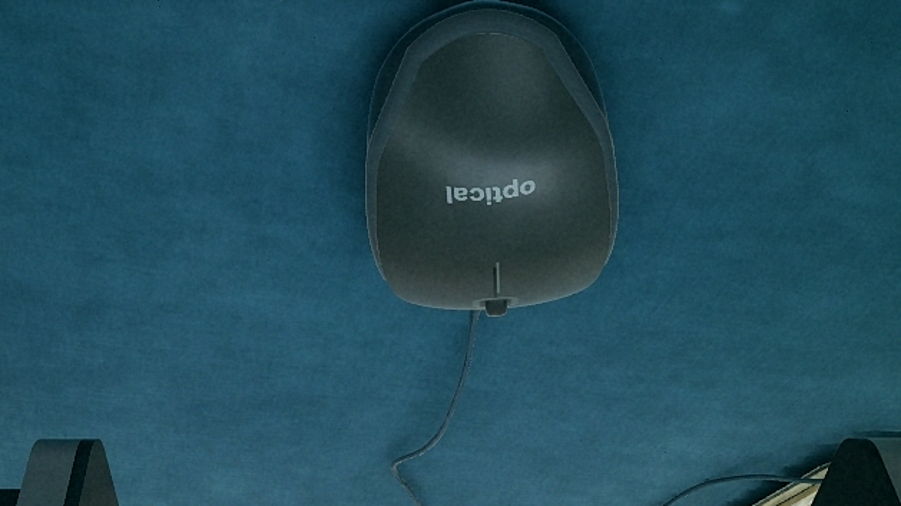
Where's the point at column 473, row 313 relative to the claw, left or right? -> right
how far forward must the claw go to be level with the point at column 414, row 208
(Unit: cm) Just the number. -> 12
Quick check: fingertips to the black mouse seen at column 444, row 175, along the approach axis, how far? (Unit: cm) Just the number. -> 11
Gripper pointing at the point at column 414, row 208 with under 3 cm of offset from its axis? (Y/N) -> N
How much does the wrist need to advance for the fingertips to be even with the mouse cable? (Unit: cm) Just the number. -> 16
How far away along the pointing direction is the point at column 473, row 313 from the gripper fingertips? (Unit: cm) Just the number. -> 16
